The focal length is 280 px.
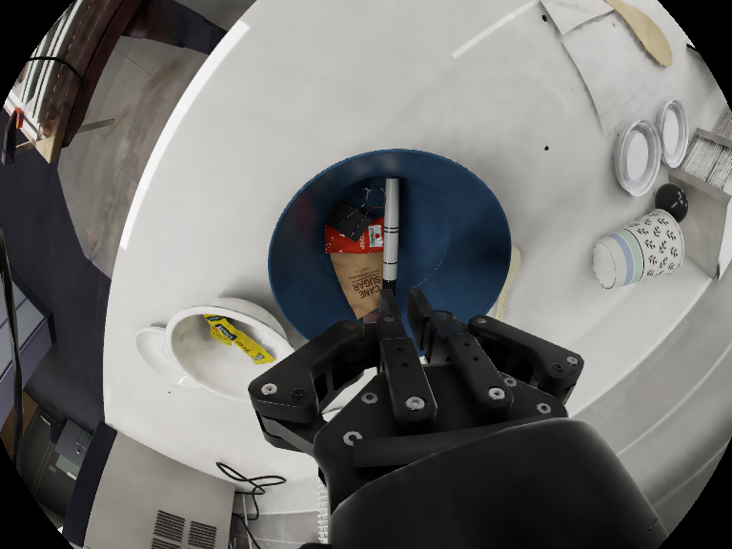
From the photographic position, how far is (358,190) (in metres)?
0.21

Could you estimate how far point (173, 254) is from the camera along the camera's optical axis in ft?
0.77

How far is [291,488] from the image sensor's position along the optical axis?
63.7 centimetres

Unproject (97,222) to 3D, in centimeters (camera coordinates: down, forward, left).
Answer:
(-28.8, 99.5, 149.0)

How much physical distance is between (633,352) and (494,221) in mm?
360

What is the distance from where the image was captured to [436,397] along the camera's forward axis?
0.08m

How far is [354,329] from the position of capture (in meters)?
0.12

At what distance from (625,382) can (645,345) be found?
0.06 metres

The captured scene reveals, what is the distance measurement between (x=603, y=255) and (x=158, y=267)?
0.50m

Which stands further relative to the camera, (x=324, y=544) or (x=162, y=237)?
(x=162, y=237)

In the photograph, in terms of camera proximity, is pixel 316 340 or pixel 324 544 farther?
pixel 316 340

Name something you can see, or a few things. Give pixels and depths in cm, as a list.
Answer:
- felt pen (394,208): 20.6 cm
- paper cup (626,258): 20.9 cm
- binder clip (352,218): 21.8 cm
- ketchup sachet (375,229): 22.8 cm

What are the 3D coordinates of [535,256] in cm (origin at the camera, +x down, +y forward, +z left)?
(-1.9, 26.2, -18.4)

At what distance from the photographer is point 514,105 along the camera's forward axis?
178 mm

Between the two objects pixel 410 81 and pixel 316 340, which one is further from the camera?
pixel 410 81

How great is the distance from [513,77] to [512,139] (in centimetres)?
5.6

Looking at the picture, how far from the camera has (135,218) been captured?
0.21m

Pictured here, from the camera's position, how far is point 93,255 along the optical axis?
43.15 inches
